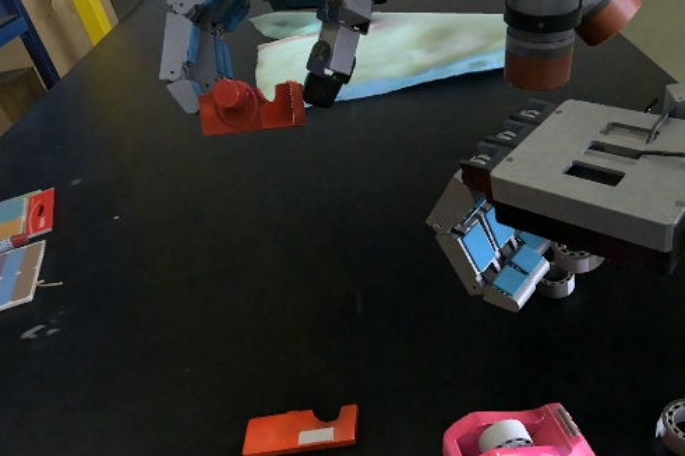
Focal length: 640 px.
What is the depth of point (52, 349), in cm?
66.2
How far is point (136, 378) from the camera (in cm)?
60.5
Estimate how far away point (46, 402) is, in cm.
59.9
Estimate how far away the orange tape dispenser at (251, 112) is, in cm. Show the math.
True span ~ 3.8 cm
Opposite edges: (249, 85), (253, 130)
Span in pixels = sqrt((253 - 249)**2 + (130 - 85)**2) = 45 px
Distance = focal length * true span / span in pixels = 640 * 3.8 / 45 = 54.0 cm
